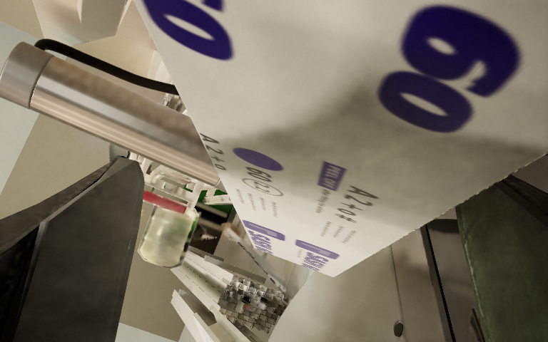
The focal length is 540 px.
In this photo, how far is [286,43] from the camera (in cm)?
6.4

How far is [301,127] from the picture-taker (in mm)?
91

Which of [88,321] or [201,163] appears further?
[201,163]

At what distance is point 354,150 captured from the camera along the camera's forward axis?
3.64 inches

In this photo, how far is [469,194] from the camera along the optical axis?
0.305 ft

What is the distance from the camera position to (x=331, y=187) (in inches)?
4.86

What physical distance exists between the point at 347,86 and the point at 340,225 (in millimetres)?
100

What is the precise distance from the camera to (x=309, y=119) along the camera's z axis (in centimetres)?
8.6

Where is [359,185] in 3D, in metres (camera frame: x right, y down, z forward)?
(0.018, 0.003, 0.113)

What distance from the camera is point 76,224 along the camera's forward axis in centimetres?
10.6

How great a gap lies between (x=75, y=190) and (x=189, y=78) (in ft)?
0.15

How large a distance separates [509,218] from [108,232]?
0.286 ft

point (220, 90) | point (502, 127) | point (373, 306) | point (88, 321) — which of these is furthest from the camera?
point (373, 306)

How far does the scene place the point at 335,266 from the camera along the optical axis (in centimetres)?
28.0

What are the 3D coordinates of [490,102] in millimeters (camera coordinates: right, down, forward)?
(24, -8, 60)

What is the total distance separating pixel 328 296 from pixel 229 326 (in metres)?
0.17

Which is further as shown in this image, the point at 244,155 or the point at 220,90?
the point at 244,155
